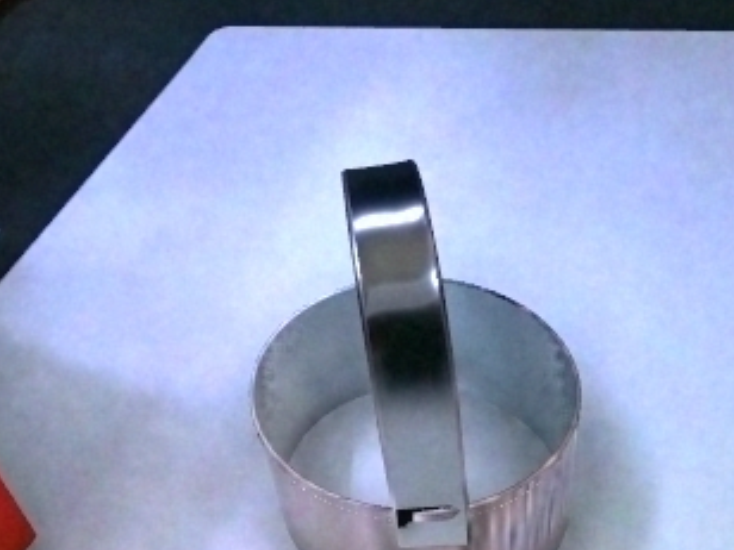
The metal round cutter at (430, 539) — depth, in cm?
Looks like 14.0 cm.
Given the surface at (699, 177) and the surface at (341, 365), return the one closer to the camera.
Looks like the surface at (341, 365).
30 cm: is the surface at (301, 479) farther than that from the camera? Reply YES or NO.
NO
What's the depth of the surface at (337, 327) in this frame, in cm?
Roughly 17.9 cm.
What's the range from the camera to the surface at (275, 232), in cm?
It's 24.4 cm away.
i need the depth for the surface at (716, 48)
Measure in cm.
Approximately 28.9 cm.
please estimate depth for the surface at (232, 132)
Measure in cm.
28.7 cm, roughly.
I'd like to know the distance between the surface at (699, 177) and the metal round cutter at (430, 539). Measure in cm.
Approximately 14.5 cm.
